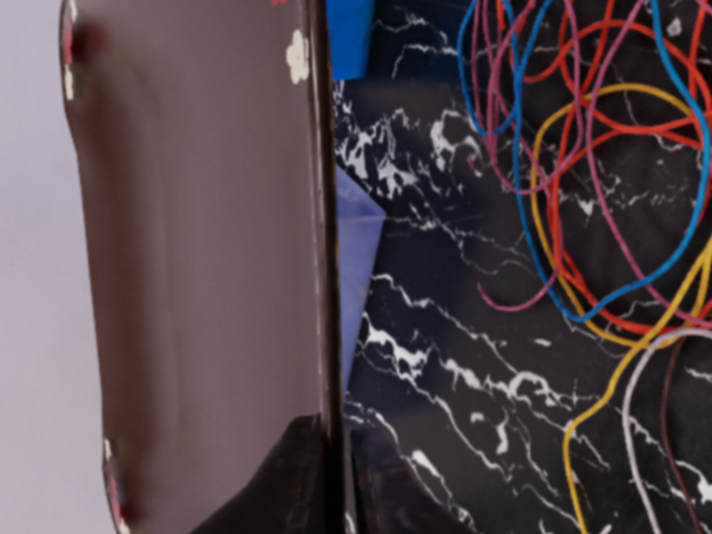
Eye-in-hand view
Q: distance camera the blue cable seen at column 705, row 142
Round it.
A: 0.26 metres.
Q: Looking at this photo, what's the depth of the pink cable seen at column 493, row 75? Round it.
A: 0.29 metres.
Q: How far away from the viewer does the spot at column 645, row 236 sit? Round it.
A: 0.30 metres.
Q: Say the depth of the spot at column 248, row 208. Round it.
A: 0.19 metres.
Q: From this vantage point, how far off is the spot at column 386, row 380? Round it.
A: 0.49 metres.
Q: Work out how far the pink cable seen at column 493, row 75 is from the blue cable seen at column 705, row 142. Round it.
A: 0.08 metres.
